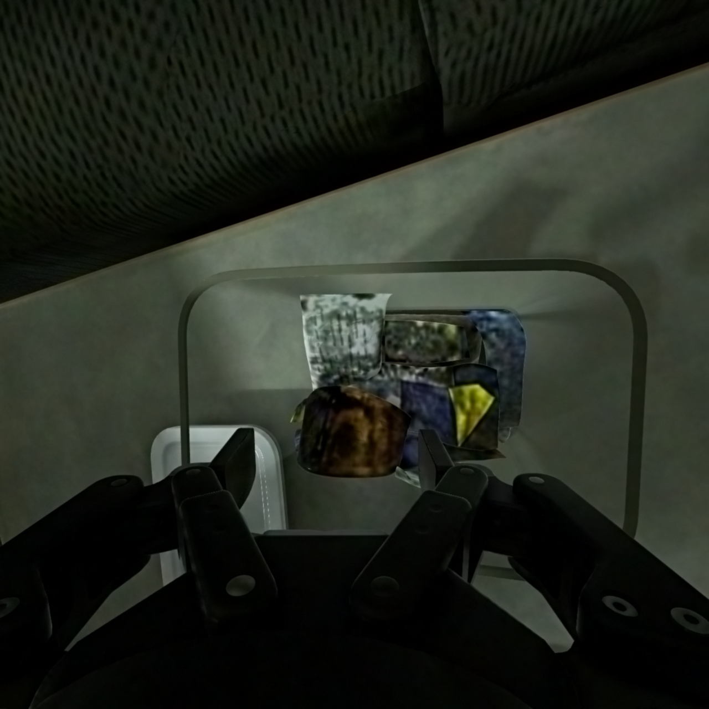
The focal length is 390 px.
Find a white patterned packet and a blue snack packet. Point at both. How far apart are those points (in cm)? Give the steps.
White patterned packet: pixel (349, 346), depth: about 21.3 cm
Blue snack packet: pixel (499, 333), depth: about 22.3 cm
Offset in the image plane: about 8.6 cm
Depth offset = 22.3 - 21.3 = 1.0 cm
Straight-line distance = sqrt(offset in the image plane^2 + depth offset^2) = sqrt(8.6^2 + 1.0^2) = 8.7 cm
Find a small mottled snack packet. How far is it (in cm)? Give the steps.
Position in the image: (434, 340)
Edge pixels: (385, 341), (466, 341)
Size in pixels = 466 - 385 = 81 px
Actual size: about 4.6 cm
Distance from the camera = focal length * actual size / size in pixels = 390 * 4.6 / 81 = 22.1 cm
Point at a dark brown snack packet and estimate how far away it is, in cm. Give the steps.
Position in the image: (353, 431)
Edge pixels: (302, 425), (404, 443)
Size in pixels = sqrt((404 - 302)^2 + (443 - 425)^2) = 104 px
Actual size: about 5.6 cm
Distance from the camera = focal length * actual size / size in pixels = 390 * 5.6 / 104 = 21.0 cm
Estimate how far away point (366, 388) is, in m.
0.228
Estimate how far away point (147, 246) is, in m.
0.507
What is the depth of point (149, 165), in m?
0.371
